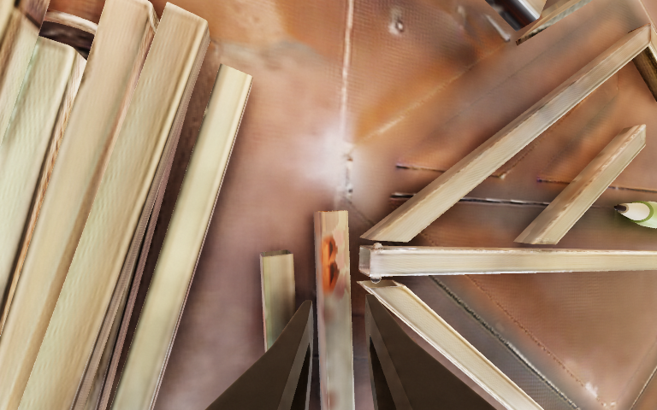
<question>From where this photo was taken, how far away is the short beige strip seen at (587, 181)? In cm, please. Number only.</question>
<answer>16.9</answer>
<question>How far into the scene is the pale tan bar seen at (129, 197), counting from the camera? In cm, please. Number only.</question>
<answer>8.0</answer>
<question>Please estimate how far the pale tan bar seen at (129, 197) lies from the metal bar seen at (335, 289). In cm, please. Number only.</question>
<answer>7.8</answer>
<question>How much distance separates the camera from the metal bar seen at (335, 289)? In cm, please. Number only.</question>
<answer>11.4</answer>
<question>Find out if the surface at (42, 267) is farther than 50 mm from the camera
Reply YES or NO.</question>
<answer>YES</answer>
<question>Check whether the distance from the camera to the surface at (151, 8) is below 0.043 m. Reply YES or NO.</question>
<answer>NO</answer>
